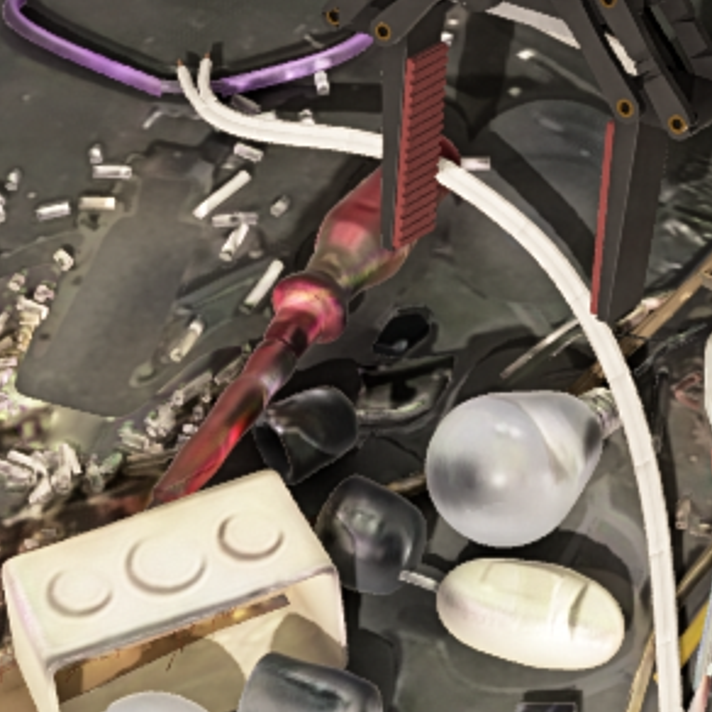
the dark grey lamp holder at <327, 703> to the light bulb at <503, 484> straight line ... 0.10 m.
the cream junction box at <159, 591> z distance from camera ... 1.81 m.
the light bulb at <503, 484> distance to camera ... 1.85 m.
dist the spot at pixel <208, 96> to the spot at pixel <291, 498> ... 0.22 m.
the spot at pixel <564, 40> distance from lens ... 2.02 m.
the dark grey lamp holder at <327, 703> depth from viewpoint ... 1.80 m.
distance from the spot at pixel <293, 403> to the cream junction box at <159, 591> ... 0.12 m.
